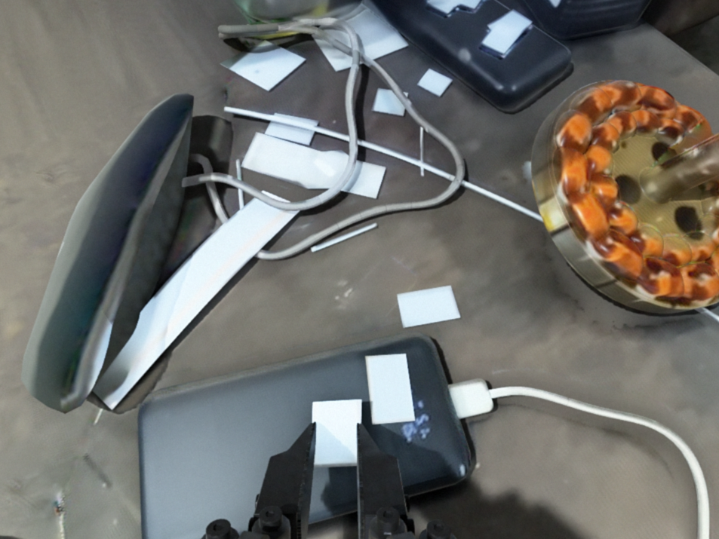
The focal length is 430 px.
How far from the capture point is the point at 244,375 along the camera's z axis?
0.662 feet

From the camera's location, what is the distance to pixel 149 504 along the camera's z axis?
17.9 cm

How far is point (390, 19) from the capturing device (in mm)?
311

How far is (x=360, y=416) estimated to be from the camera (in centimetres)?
18.3

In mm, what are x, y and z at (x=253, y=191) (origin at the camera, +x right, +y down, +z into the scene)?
(-61, -44, 244)

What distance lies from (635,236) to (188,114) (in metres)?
0.236

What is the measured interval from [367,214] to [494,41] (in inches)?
5.99

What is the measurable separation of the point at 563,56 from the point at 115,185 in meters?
0.282

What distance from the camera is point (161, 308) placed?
0.717ft

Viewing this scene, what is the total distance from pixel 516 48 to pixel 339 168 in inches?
5.71

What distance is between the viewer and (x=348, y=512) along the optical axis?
18.3cm

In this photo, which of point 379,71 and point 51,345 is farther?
point 379,71

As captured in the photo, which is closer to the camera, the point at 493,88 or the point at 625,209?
the point at 625,209

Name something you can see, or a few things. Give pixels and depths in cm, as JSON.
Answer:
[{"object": "long white strip", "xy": [248, 237], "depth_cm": 24.0}, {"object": "copper wound stator", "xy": [693, 240], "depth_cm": 21.9}, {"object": "grey curved shell", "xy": [62, 361], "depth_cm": 17.5}, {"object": "black plastic case", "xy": [525, 68], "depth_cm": 28.2}, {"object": "grey looped cord", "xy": [302, 23], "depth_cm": 30.2}]

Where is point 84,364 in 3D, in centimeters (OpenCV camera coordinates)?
(-11.4, 3.9, 17.6)

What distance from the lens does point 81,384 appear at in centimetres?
17.6

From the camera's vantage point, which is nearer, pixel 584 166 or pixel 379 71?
pixel 584 166

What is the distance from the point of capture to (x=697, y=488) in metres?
0.192
